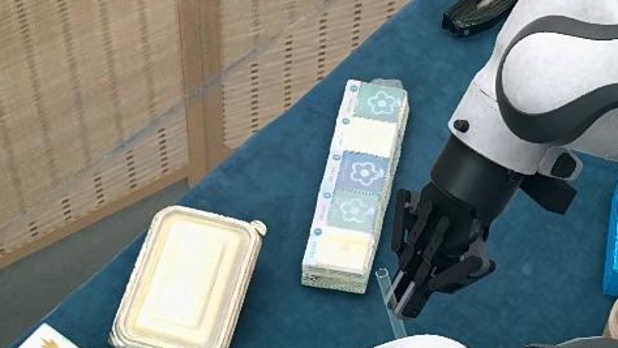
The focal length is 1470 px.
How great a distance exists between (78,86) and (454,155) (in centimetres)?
108.7

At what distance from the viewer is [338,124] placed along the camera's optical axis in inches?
66.93

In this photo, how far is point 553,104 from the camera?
110.5 cm

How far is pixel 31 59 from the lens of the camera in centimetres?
213.4

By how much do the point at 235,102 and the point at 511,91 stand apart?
1393 millimetres

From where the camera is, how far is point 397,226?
134.4 centimetres

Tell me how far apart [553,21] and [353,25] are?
4.342 ft

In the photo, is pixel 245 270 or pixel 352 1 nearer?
pixel 245 270

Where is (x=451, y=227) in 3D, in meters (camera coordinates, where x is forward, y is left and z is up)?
(1.288, -0.125, -0.047)

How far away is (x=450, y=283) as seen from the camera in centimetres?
128.5

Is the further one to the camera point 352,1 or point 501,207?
point 352,1

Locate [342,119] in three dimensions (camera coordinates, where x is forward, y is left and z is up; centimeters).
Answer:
(170.4, -3.9, 6.4)

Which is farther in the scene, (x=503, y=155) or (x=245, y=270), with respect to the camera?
(x=245, y=270)

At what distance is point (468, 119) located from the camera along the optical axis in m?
1.258

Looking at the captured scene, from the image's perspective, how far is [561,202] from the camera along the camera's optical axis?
51.38 inches

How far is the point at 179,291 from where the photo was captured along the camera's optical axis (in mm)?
1542

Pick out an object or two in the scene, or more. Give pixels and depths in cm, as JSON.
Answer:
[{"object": "black stapler", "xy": [479, 1], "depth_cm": 186.8}, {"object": "clear straw", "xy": [402, 334], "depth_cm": 135.0}]

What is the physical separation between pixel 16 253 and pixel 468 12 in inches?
38.88
